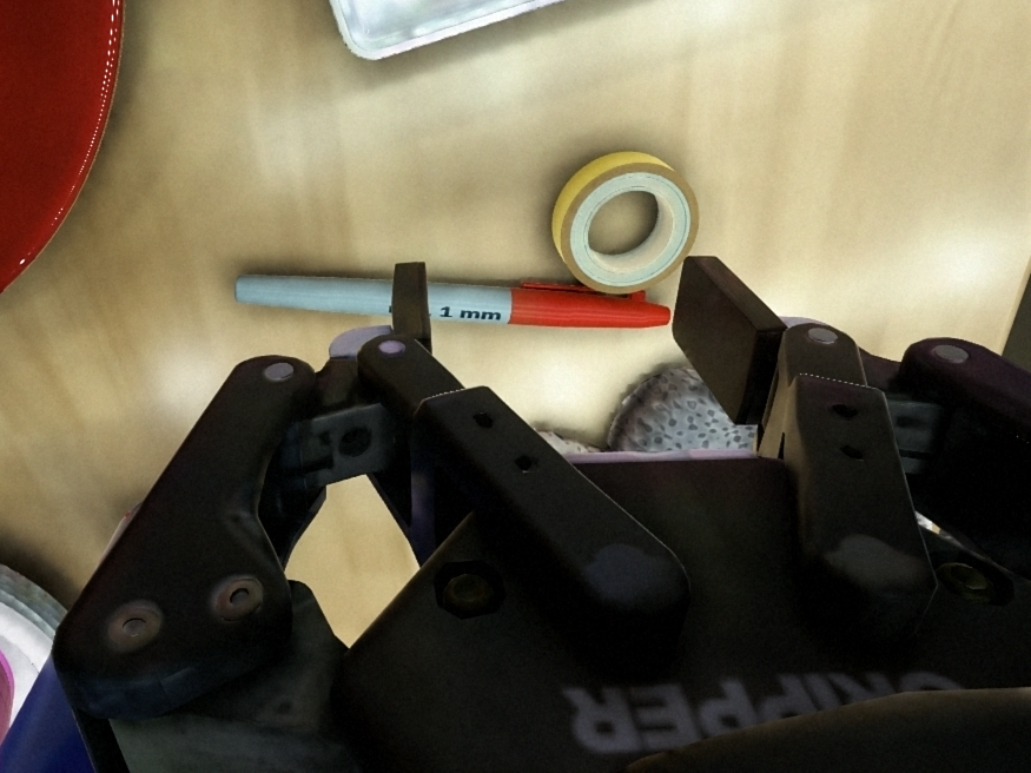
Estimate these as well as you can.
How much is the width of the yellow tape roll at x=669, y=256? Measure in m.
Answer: 0.04
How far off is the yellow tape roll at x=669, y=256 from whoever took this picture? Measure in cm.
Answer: 22
